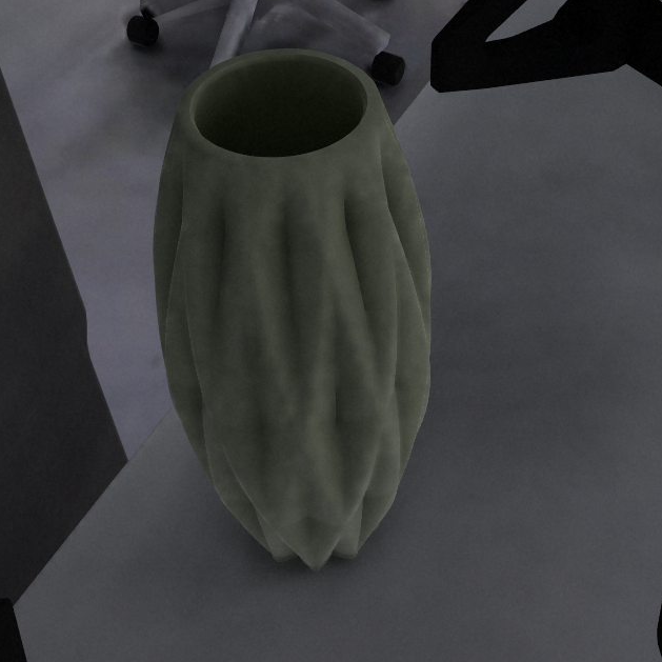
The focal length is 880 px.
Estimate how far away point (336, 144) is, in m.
0.129
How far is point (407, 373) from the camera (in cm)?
16.3
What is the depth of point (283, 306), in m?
0.139
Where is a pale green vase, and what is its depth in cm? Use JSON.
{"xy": [277, 315], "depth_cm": 14.0}
